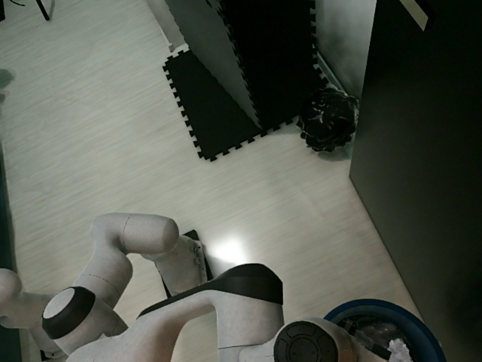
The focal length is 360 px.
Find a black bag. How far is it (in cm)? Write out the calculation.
Location: (326, 111)
Opposite edges: (313, 149), (341, 90)
Apparent size = sqrt((341 - 313)^2 + (149 - 90)^2) = 65 px
Physical size ≈ 22.1 cm
Distance = focal length * physical size / apparent size = 360 * 22.1 / 65 = 122.4 cm
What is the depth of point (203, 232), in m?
1.345
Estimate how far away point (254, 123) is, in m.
1.440
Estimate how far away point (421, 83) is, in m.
0.568
